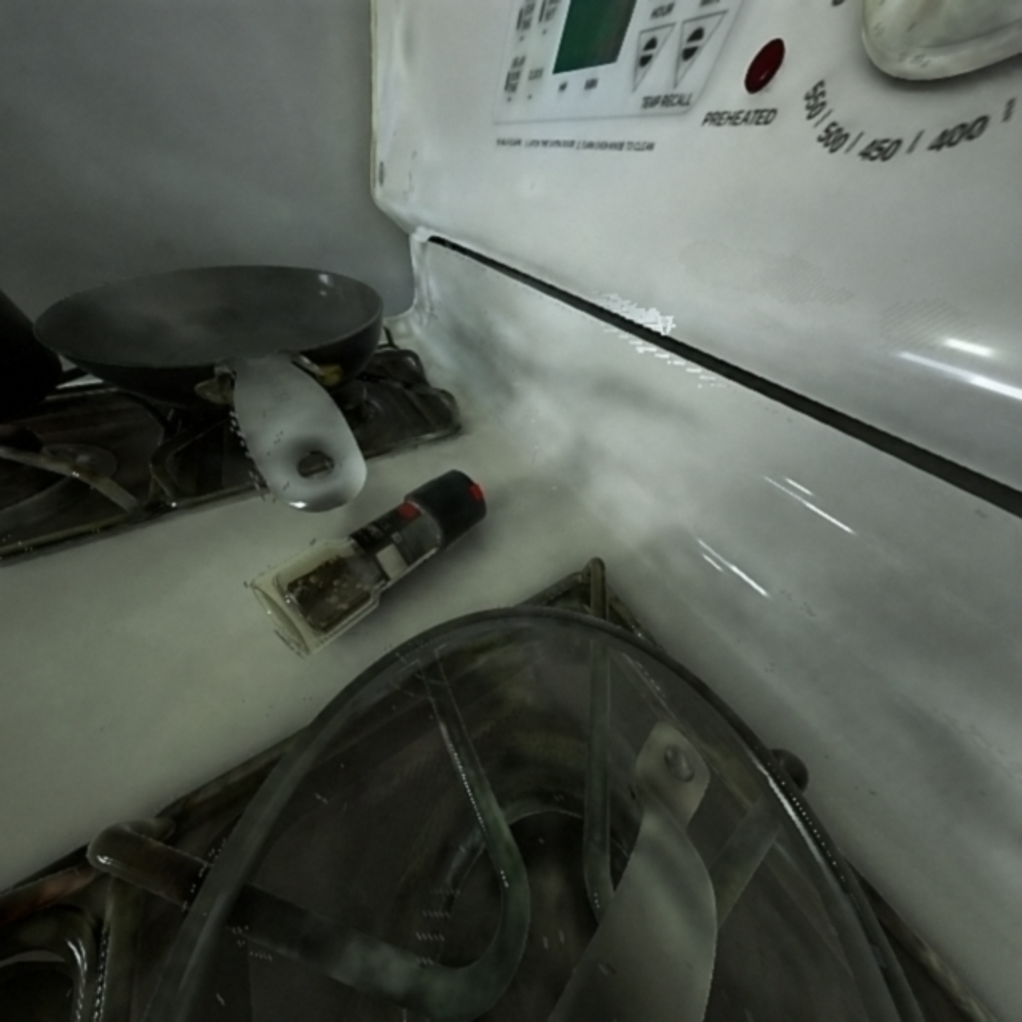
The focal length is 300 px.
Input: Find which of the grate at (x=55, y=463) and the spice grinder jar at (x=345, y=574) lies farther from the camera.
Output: grate
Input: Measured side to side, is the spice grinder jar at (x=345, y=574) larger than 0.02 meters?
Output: Yep.
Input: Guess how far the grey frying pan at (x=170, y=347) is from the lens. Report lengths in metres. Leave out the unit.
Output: 0.250
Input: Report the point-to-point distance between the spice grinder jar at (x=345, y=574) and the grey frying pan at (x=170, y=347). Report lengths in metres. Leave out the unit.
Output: 0.287
